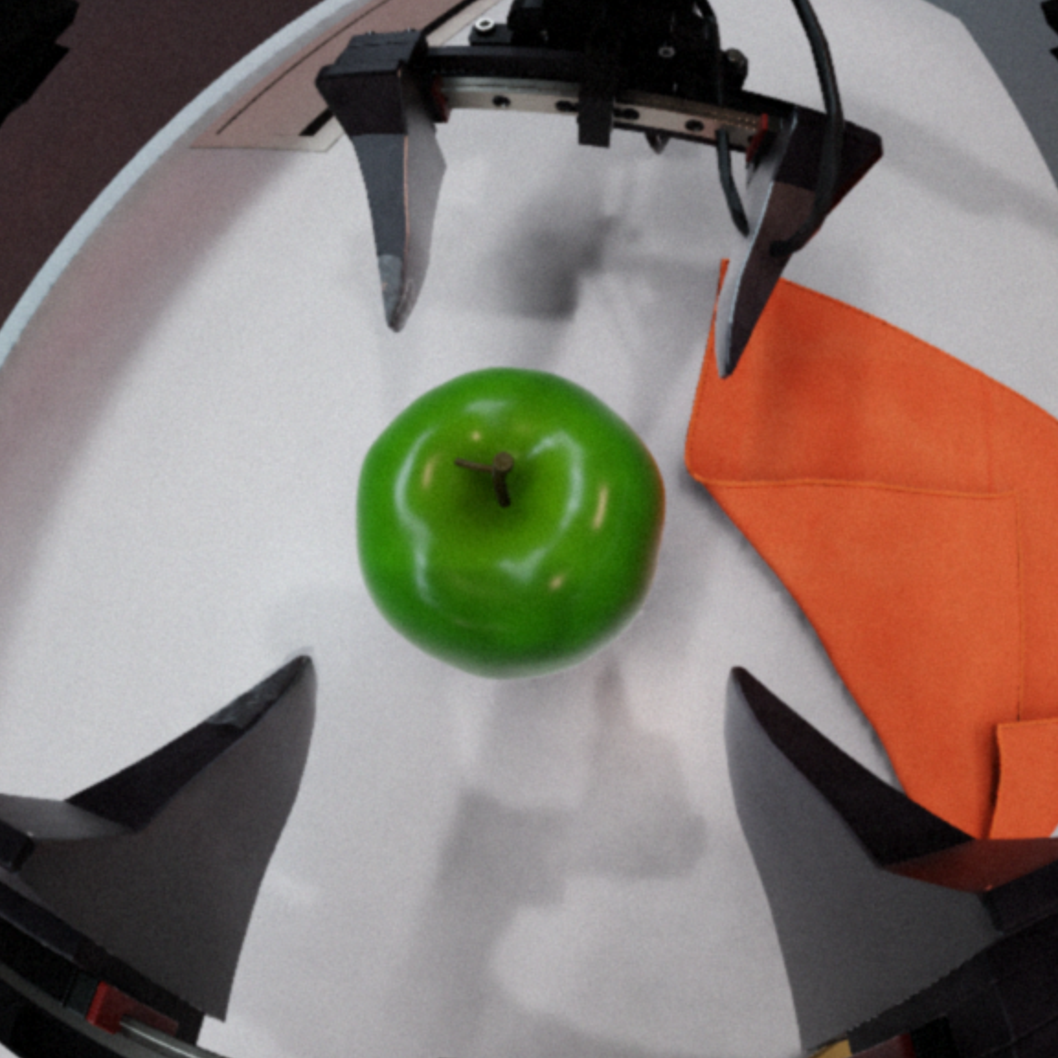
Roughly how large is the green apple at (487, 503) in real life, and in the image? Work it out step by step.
True size ≈ 7.2 cm
Edges: (398, 414), (619, 635)
Apparent size = √((619 - 398)² + (635 - 414)²) = 313 px
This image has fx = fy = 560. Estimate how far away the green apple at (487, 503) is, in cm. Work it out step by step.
Depth = focal length · true size / apparent size = 560 · 7.2 / 313 = 12.9 cm
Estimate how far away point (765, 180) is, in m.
0.132
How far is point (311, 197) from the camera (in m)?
0.243
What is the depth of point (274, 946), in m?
0.139
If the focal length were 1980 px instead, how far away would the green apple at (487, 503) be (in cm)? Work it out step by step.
Depth = focal length · true size / apparent size = 1980 · 7.2 / 313 = 45.5 cm
